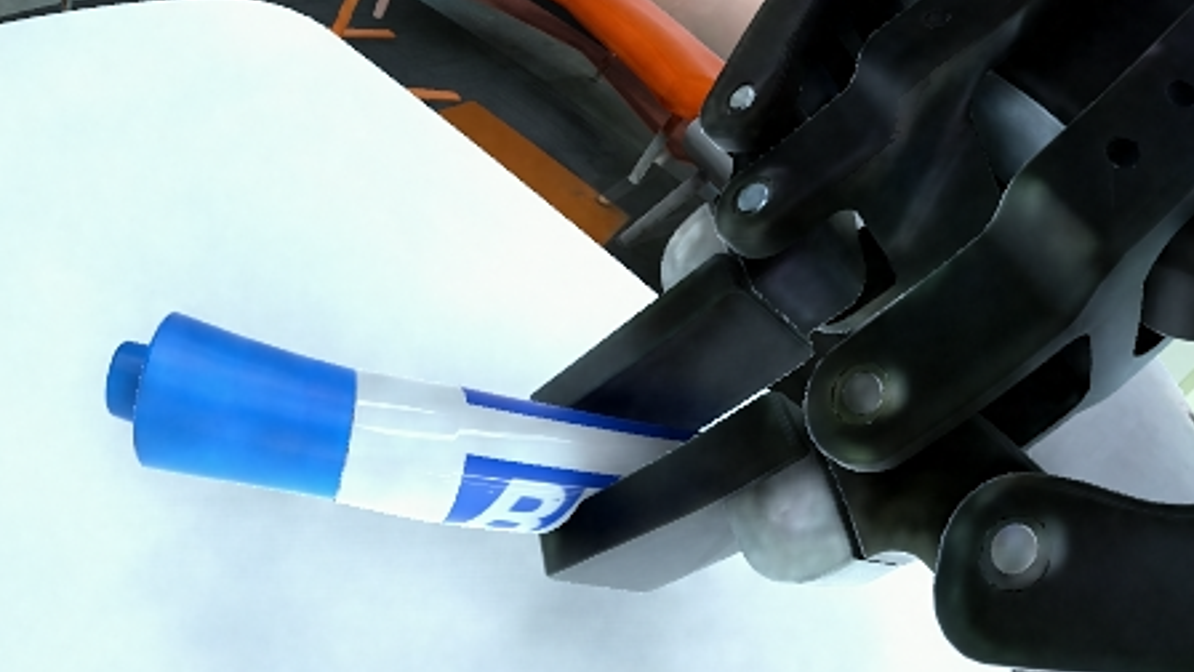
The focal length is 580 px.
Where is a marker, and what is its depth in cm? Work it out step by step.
Pixel: (553, 462)
Edge pixels: (505, 530), (529, 400)
Size in pixels = sqrt((529 - 505)^2 + (530 - 400)^2) = 132 px
Physical size ≈ 1.6 cm
Distance from the camera = focal length * physical size / size in pixels = 580 * 1.6 / 132 = 7.0 cm
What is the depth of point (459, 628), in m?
0.083
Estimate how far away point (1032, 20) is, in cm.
4.3
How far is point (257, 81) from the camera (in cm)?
15.1
